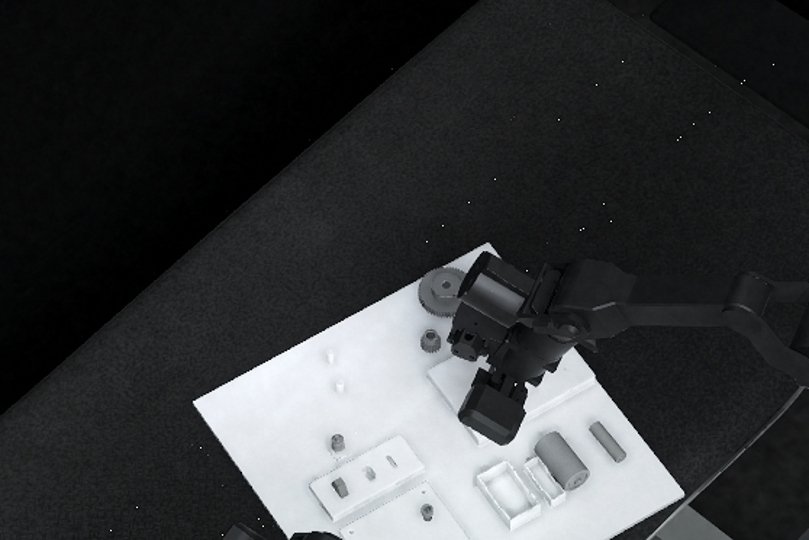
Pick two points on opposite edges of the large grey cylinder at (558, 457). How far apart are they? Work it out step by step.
True size ≈ 6.6 cm
Endpoints: (542, 437), (581, 485)
Size in the image = sqrt((581 - 542)^2 + (485 - 437)^2) = 62 px
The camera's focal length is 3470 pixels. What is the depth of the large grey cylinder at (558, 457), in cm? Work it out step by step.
Depth = focal length * true size / size in the image = 3470 * 6.6 / 62 = 369.4 cm
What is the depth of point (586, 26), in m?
4.032
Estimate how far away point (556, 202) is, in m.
3.905
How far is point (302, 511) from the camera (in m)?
3.705
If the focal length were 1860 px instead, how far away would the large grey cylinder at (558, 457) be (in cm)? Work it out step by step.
Depth = focal length * true size / size in the image = 1860 * 6.6 / 62 = 198.0 cm
